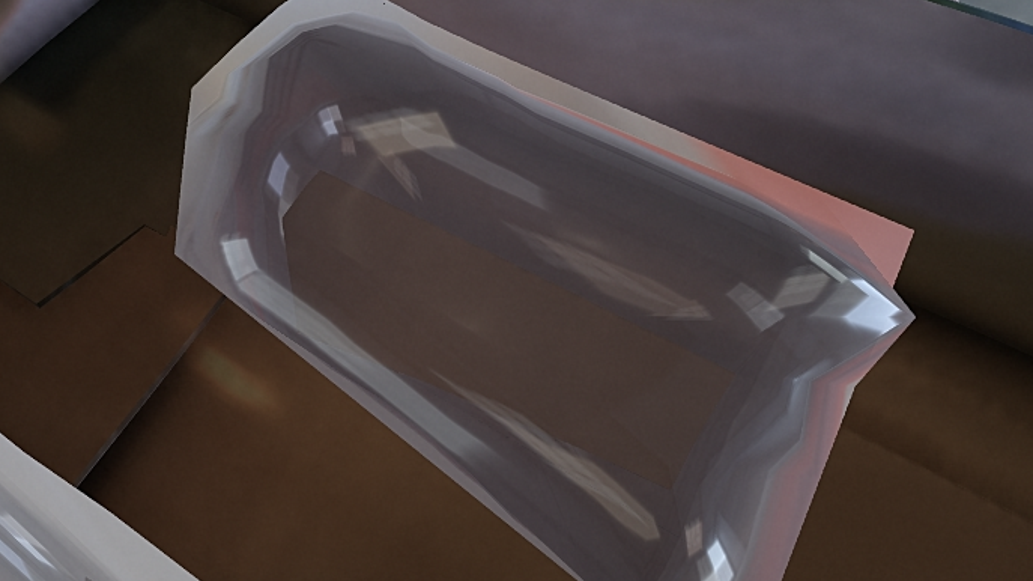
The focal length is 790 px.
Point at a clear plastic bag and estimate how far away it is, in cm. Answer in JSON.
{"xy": [499, 267], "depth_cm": 7.7}
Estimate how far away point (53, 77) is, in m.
0.134
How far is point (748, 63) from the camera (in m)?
0.090
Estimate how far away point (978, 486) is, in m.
0.088
